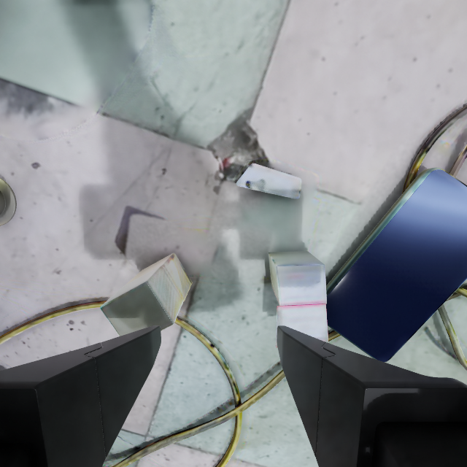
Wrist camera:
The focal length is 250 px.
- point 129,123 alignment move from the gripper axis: Left 81 mm and up 129 mm
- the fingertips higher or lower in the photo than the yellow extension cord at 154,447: Higher
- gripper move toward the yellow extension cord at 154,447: Left 75 mm, down 190 mm and forward 96 mm
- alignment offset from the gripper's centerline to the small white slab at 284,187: Right 50 mm and up 75 mm
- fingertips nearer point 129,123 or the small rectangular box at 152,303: The small rectangular box at 152,303
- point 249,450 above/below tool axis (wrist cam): Down 204 mm
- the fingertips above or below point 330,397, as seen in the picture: Above
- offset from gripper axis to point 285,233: Right 55 mm and up 35 mm
